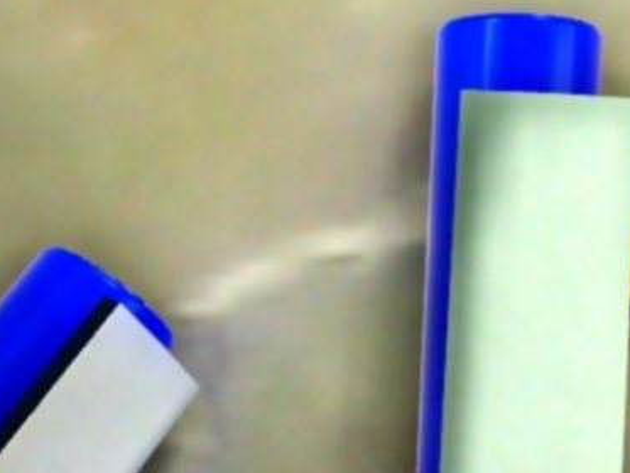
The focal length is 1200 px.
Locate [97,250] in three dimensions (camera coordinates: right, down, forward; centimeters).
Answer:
(-2.7, 0.2, 15.0)

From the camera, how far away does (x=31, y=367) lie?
0.127 m

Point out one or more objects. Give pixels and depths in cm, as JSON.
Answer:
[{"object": "pale backing paper", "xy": [559, 342], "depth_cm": 12.2}]

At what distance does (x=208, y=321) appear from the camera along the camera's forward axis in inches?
5.82

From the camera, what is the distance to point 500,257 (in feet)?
0.403

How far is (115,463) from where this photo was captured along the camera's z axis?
13.2 cm

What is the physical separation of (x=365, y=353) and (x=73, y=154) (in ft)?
0.143

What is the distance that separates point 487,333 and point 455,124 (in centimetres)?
2.3

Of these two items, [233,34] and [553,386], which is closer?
[553,386]

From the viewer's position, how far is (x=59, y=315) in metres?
0.129

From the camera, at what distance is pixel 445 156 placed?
13.1 centimetres

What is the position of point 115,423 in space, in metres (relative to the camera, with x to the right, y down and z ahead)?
(-0.021, 0.020, 0.130)

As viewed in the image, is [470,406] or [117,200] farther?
[117,200]

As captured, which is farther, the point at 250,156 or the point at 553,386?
the point at 250,156

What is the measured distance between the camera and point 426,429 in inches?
5.17

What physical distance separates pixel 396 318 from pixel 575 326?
29mm

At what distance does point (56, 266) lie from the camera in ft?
0.435

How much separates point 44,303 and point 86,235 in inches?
0.82
